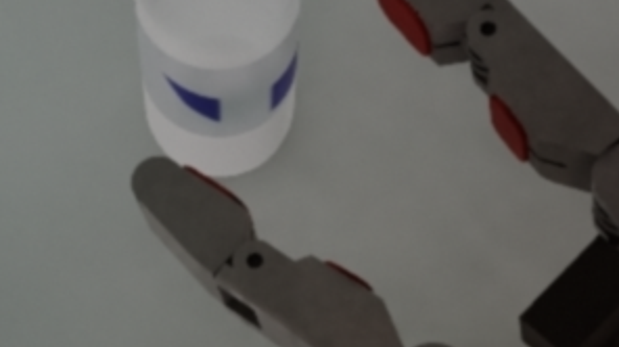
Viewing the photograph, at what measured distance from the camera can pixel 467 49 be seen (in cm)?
93.2

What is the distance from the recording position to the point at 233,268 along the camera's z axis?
88.5cm

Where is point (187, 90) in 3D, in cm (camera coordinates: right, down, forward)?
(-4.5, -3.1, 92.4)

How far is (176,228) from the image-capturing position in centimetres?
89.5

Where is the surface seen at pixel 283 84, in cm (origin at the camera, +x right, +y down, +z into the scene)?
(-1.0, -3.4, 95.1)

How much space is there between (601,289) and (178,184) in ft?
0.528

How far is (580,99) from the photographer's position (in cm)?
89.5

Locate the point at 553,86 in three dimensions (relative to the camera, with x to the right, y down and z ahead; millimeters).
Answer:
(87, -31, 899)

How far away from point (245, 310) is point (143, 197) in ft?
0.183

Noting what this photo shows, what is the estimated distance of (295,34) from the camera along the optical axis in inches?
36.20

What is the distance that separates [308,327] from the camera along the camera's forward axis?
0.873 m

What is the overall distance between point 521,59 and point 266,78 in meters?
0.094

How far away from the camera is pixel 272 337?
2.965ft

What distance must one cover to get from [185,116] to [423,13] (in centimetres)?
10.3

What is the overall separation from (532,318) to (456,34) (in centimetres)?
13.2

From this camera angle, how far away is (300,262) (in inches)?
34.77

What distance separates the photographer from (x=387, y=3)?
36.91 inches

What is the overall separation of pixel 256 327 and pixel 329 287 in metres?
0.043
